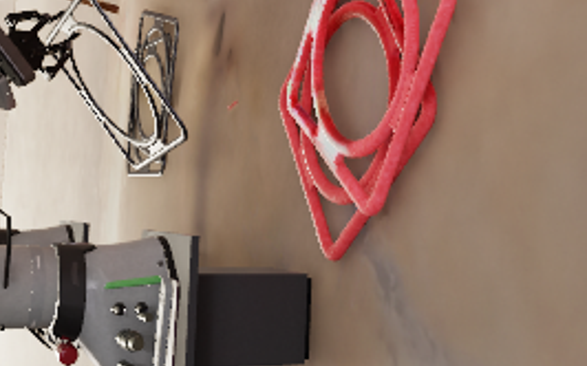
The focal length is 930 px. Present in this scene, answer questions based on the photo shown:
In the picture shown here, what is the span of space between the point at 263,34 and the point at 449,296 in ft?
2.255

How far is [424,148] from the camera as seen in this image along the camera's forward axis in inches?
43.86

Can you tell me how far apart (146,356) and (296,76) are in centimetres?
45.5

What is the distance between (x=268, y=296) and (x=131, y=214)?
103.9 cm

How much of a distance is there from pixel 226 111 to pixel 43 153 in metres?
1.973

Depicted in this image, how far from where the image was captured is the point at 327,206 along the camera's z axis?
133.8 centimetres

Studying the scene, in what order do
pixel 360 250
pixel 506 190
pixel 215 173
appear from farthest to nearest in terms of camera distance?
pixel 215 173 → pixel 360 250 → pixel 506 190

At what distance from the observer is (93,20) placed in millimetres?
2895

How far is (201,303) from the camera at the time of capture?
129.5 centimetres

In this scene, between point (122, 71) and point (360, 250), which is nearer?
point (360, 250)

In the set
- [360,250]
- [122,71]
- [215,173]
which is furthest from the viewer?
[122,71]

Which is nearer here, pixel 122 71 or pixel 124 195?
pixel 124 195

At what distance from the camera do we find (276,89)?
151.9 cm

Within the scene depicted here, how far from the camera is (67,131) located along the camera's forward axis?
3.159m

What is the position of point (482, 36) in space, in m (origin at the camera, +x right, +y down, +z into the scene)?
(0.208, -0.162, 1.018)

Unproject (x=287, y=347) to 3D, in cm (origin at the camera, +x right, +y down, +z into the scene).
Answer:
(-0.7, 23.5, 134.9)

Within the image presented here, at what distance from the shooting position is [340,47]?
1.322 meters

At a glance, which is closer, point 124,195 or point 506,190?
point 506,190

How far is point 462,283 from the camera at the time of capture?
103.4cm

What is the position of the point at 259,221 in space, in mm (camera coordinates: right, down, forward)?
(-56, 64, 1560)

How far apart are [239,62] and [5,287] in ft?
2.115

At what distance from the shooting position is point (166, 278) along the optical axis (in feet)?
4.174

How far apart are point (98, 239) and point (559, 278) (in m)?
1.980
